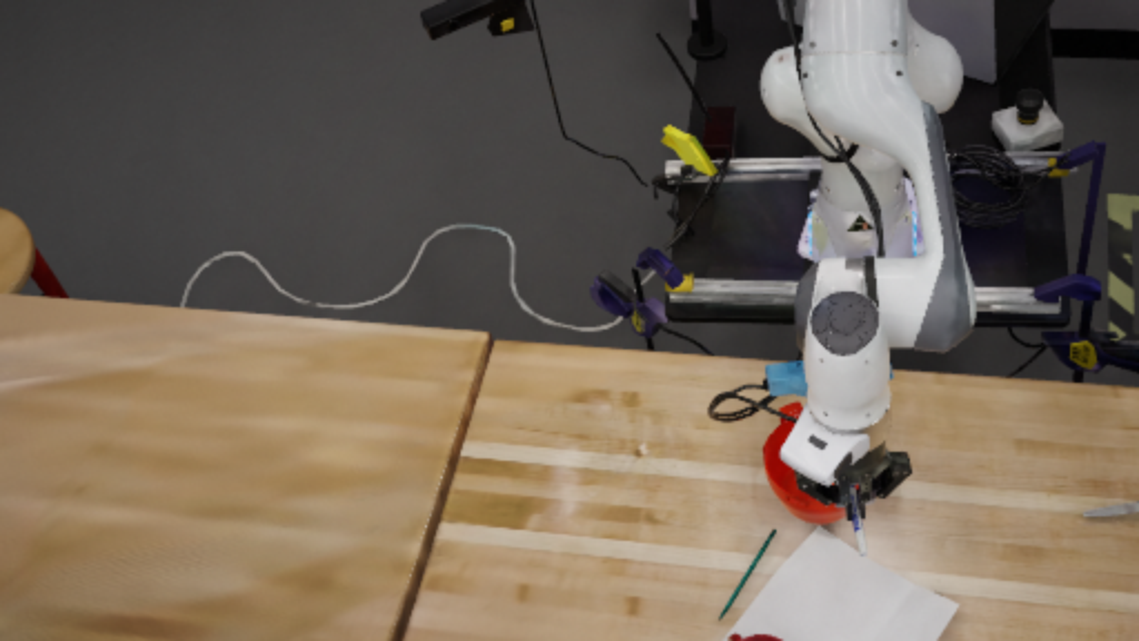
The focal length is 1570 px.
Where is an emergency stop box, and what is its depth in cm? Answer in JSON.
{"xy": [1028, 127], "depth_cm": 236.4}
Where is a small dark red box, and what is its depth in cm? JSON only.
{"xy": [712, 139], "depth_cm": 244.2}
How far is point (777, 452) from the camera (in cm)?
200.3
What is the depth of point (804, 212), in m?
2.379
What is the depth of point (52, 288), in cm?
312.0
